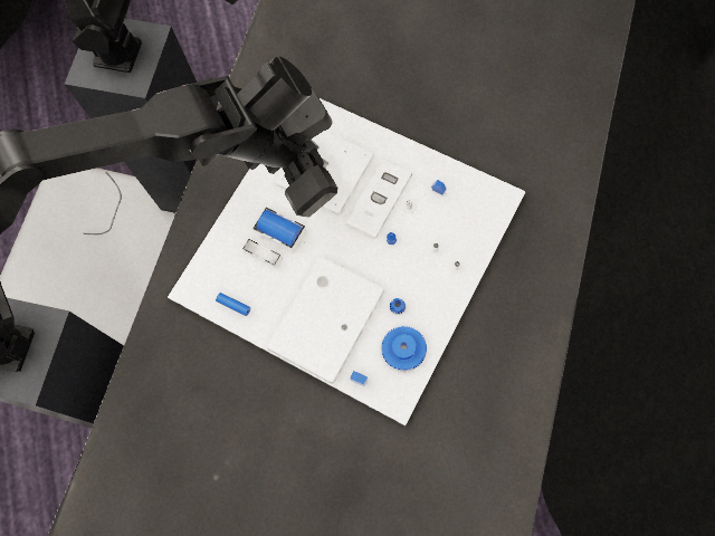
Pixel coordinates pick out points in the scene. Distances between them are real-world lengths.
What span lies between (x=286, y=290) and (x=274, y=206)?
0.13m

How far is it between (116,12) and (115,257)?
69.9 centimetres

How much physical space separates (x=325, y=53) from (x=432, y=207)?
0.32 metres

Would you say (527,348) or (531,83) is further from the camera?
(531,83)

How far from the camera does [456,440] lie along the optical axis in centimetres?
98.2

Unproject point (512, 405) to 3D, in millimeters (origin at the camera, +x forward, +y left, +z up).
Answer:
(993, -208, -186)

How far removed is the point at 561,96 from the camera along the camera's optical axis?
1140 millimetres

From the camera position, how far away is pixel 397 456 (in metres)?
0.98

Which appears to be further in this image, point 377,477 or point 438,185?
point 438,185

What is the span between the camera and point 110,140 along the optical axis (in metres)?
0.75

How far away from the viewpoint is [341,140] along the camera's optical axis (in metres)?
1.12

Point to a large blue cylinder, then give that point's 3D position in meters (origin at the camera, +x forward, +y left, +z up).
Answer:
(282, 231), at (1.048, 0.107, 0.052)

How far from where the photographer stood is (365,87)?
1163mm

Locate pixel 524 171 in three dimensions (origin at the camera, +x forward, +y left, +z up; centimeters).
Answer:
(110.3, -25.0, 14.4)

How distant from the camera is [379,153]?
1115mm

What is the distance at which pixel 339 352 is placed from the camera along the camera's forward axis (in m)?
1.01

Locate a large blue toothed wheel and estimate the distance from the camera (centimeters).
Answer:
(419, 343), 100.8 centimeters

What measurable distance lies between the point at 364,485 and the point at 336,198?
0.41 metres
